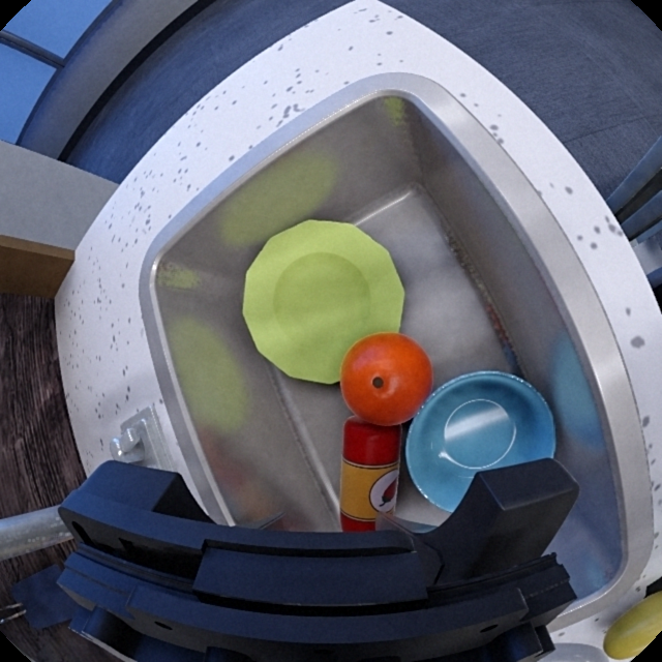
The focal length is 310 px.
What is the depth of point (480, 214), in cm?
11.0
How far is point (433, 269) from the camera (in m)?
0.173
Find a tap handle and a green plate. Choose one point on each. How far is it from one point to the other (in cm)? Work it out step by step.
Tap handle: pixel (120, 450), depth ≈ 13.0 cm
Green plate: pixel (338, 295), depth ≈ 18.5 cm
Gap across the image ≈ 14.5 cm
Depth gap = 18.5 − 13.0 = 5.5 cm
Distance = √(gap across the image² + depth gap²) = √(14.5² + 5.5²) = 15.5 cm
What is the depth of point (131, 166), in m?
1.174
